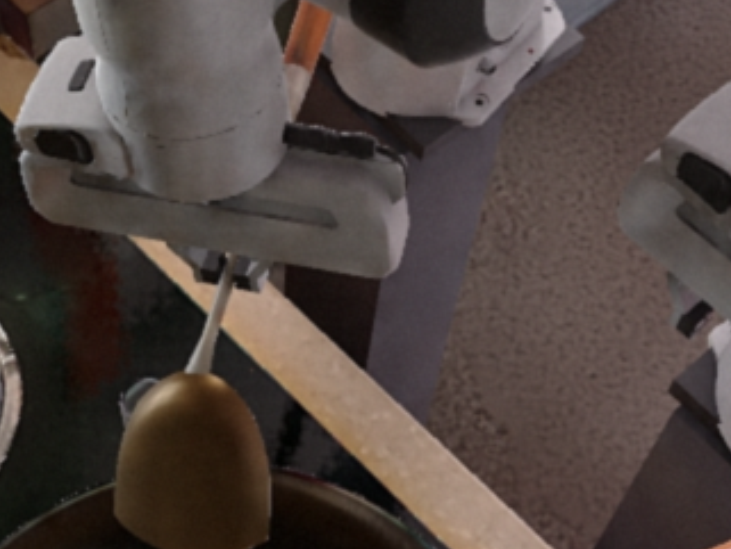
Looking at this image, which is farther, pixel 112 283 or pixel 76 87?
pixel 112 283

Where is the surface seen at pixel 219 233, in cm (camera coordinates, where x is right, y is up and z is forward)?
(-7.6, 2.1, 74.6)

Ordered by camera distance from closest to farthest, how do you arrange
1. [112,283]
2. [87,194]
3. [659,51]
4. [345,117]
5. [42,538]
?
1. [87,194]
2. [42,538]
3. [112,283]
4. [345,117]
5. [659,51]

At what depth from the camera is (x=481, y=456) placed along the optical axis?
6.350 ft

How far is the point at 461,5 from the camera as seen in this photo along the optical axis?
604 millimetres

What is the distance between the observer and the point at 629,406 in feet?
6.543

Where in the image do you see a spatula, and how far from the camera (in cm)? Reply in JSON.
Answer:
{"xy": [206, 447], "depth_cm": 76.2}

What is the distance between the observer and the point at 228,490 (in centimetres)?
76.2

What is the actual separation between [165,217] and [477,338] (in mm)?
1317

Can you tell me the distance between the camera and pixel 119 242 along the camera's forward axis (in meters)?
1.161

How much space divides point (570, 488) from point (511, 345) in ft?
0.744

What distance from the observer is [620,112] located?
227.0 cm

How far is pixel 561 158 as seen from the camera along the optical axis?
2212 mm

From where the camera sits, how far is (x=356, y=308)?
150.8 centimetres

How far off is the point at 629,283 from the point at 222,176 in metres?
1.499

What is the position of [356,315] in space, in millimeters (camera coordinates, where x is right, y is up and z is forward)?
(-9, -43, 1518)

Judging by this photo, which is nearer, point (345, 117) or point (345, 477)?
point (345, 477)

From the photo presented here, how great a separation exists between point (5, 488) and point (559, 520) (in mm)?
1013
